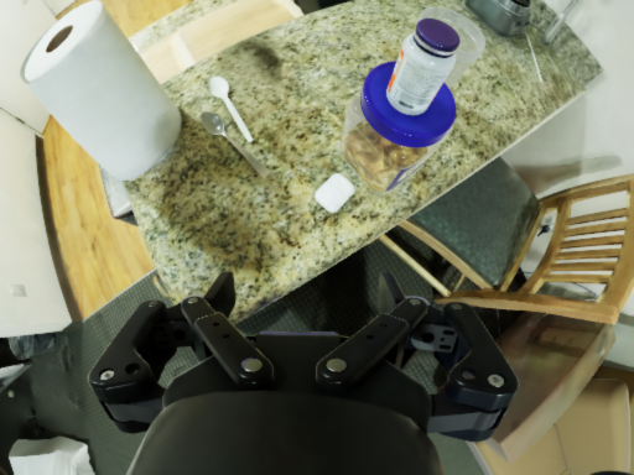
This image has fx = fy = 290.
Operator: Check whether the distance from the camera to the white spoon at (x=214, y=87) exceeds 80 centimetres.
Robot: no
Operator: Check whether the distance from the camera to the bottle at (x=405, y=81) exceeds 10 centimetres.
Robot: yes
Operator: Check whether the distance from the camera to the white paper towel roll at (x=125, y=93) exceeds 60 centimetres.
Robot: no
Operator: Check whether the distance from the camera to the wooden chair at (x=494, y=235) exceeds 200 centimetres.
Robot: no
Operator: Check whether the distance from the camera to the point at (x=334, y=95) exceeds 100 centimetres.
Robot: no
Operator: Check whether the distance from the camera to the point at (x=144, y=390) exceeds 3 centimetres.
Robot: yes
